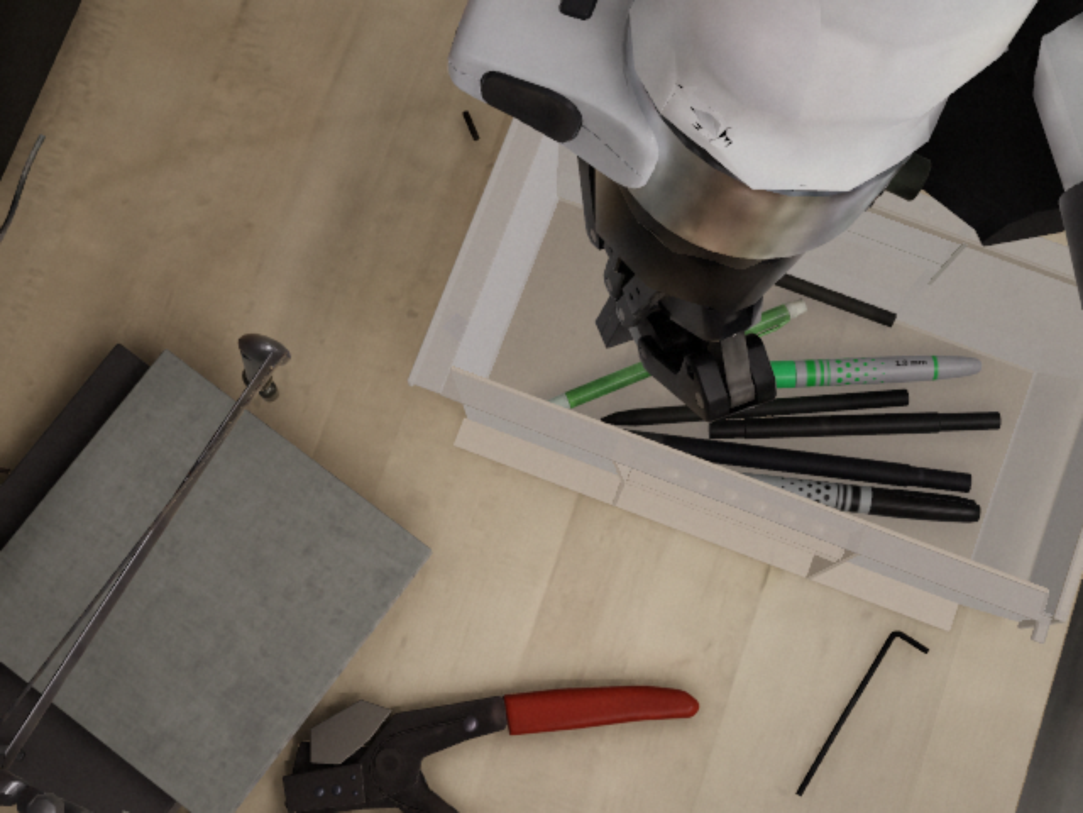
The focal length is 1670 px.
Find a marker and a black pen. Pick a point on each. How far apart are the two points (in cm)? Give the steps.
Marker: pixel (889, 371), depth ~ 76.3 cm
Black pen: pixel (750, 427), depth ~ 76.0 cm
Offset in the image plane ~ 6.9 cm
Depth offset = 76.3 - 76.0 = 0.3 cm
Total distance = sqrt(offset in the image plane**2 + depth offset**2) = sqrt(6.9**2 + 0.3**2) = 6.9 cm
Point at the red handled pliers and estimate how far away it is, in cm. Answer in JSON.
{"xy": [339, 783], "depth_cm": 72.8}
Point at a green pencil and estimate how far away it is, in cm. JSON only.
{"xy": [584, 392], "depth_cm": 76.3}
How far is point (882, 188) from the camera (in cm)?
46.5
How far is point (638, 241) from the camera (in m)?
0.515
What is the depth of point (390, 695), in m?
0.748
